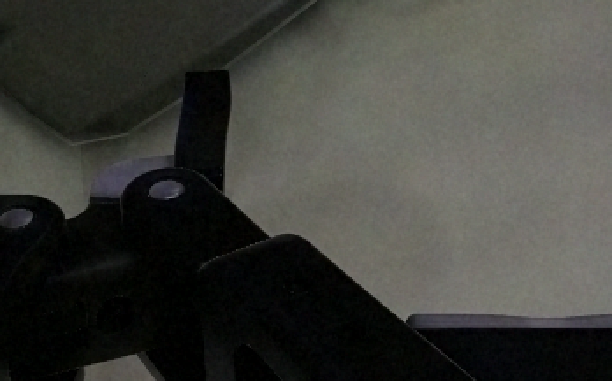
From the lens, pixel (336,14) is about 36.0 inches away.
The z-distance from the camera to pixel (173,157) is 5.4 inches.
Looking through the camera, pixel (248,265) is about 3.8 inches away.
